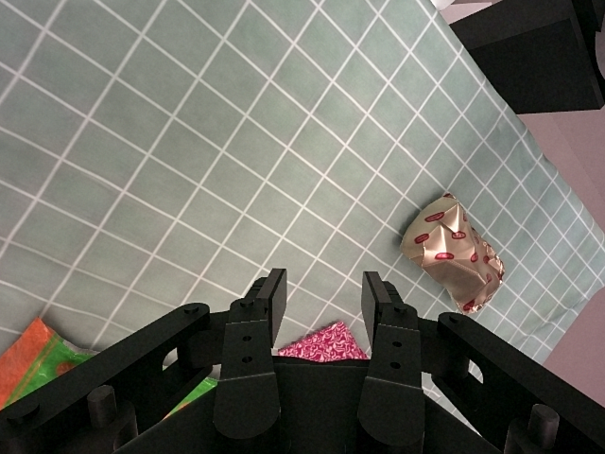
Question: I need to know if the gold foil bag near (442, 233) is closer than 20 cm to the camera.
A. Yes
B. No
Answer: B

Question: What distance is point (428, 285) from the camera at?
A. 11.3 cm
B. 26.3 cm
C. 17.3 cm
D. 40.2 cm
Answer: D

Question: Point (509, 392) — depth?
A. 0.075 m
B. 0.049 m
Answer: A

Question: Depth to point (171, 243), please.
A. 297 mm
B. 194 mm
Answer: A

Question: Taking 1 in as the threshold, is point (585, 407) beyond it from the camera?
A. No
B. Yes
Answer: B

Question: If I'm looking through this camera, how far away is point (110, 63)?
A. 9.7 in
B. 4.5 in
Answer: A

